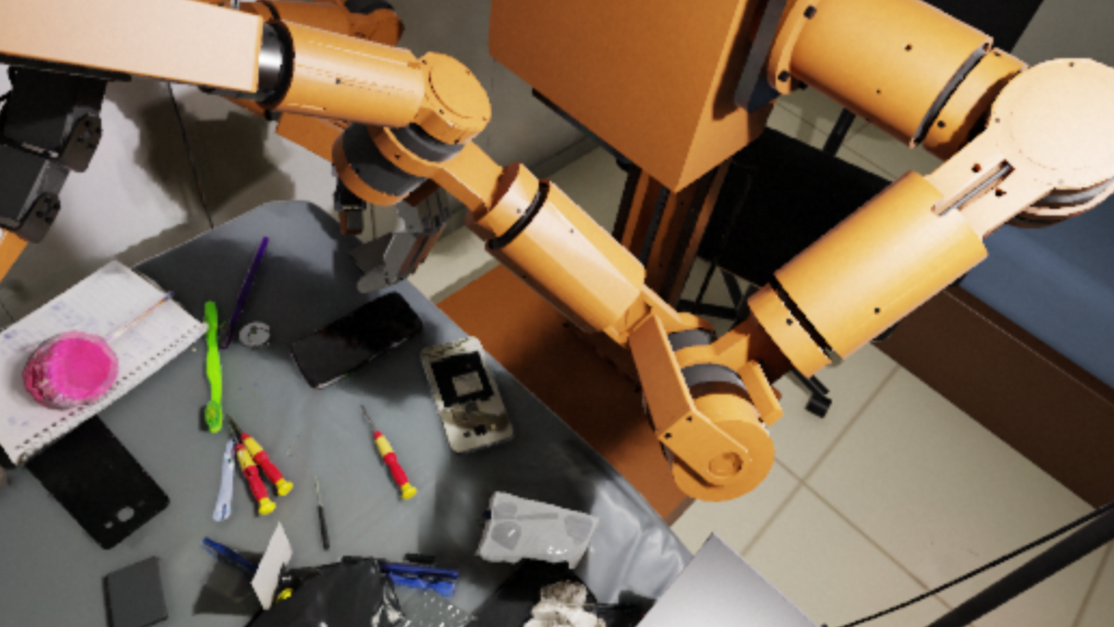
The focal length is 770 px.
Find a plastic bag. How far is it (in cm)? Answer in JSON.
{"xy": [546, 537], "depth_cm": 77.5}
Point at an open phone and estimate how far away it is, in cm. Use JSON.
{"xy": [457, 393], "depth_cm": 89.0}
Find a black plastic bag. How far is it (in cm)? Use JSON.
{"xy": [322, 621], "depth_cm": 67.7}
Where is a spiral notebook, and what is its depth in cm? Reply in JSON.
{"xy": [108, 291], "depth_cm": 89.3}
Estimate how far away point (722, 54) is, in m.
0.673
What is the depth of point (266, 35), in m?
0.404
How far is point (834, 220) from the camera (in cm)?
146.5
